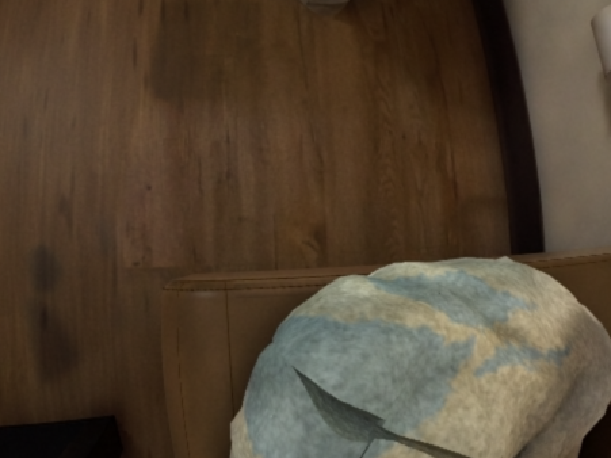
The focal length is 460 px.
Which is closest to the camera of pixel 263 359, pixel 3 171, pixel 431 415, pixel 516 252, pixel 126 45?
pixel 431 415

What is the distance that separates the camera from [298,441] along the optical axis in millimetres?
141

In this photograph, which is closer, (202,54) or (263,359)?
(263,359)

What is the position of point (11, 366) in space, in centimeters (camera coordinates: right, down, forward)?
(-59.1, 28.7, 77.6)

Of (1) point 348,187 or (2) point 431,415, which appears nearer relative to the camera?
(2) point 431,415

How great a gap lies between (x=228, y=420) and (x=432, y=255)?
0.863 metres

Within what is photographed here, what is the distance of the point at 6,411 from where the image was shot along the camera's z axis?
2.502 feet

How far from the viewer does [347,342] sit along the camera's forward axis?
0.152 metres

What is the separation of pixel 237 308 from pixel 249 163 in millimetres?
747

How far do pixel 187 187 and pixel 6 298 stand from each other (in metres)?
0.445

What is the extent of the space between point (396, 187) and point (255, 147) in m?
0.317

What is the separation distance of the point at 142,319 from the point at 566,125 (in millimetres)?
944

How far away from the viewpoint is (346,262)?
3.124 feet

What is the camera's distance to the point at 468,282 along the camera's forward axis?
0.181m

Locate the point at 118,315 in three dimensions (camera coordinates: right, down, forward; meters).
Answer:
(-0.363, 0.171, 0.840)

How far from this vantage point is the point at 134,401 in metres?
0.830

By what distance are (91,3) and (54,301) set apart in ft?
2.176

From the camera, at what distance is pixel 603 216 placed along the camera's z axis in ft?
2.484

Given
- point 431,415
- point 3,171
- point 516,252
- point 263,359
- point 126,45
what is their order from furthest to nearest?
point 516,252 > point 126,45 > point 3,171 > point 263,359 > point 431,415

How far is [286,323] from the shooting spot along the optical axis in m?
0.176

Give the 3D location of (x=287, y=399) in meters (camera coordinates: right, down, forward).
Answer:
(-0.005, 0.058, 0.150)

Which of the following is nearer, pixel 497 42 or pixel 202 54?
pixel 202 54

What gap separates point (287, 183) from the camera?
939 mm
